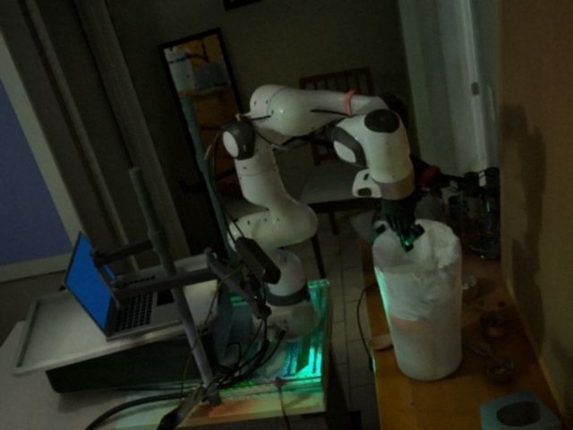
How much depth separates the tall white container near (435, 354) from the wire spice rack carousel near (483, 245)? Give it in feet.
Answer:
1.6 ft
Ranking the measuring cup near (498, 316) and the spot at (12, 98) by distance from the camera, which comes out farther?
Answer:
The spot at (12, 98)
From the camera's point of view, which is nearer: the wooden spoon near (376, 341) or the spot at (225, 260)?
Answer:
The wooden spoon near (376, 341)
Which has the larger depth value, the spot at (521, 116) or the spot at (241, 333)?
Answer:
The spot at (241, 333)
